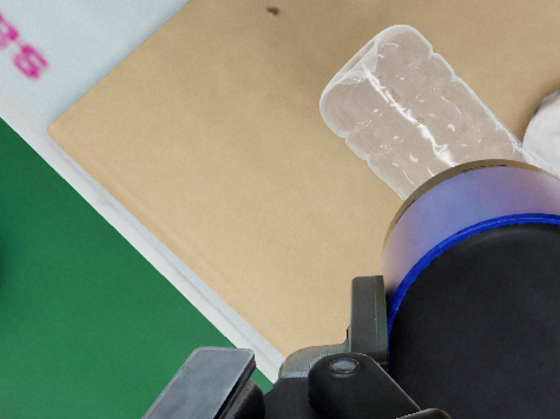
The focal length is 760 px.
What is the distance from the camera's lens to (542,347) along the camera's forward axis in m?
0.15

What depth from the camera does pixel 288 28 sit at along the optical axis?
36.3 cm

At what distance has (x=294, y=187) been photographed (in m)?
0.39

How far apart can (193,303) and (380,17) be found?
0.591 ft

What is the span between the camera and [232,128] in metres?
0.38

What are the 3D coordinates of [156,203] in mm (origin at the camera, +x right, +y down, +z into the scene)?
(-61, -3, 398)

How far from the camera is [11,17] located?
0.38 metres

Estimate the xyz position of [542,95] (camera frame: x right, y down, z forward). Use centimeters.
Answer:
(13.0, -5.7, 36.1)

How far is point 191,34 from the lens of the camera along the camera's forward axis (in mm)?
369

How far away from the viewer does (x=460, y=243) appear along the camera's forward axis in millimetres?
143

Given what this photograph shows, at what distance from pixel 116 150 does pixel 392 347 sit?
26.7 centimetres

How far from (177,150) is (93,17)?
72mm

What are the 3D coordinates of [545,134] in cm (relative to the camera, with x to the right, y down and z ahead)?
(12.7, -3.6, 35.1)

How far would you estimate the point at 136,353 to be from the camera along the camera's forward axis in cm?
44.7

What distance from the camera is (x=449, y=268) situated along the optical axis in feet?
0.47

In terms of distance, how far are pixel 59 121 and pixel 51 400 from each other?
0.17 m
